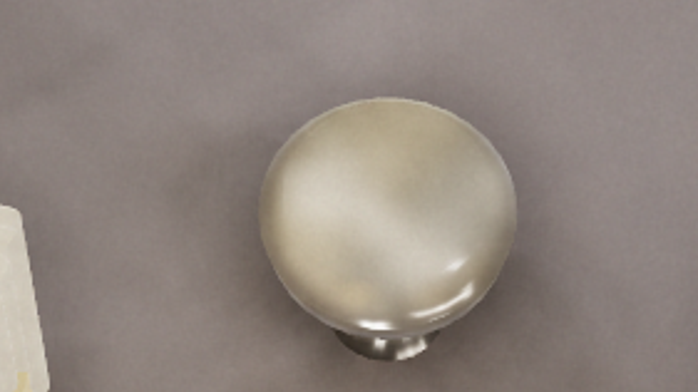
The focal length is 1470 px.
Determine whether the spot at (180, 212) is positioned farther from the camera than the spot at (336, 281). Yes
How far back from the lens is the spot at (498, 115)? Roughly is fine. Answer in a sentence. The z-distance from the camera to the spot at (498, 115) is 20 centimetres.
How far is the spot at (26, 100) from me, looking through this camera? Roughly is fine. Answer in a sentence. The camera depth at the spot at (26, 100) is 20 centimetres.
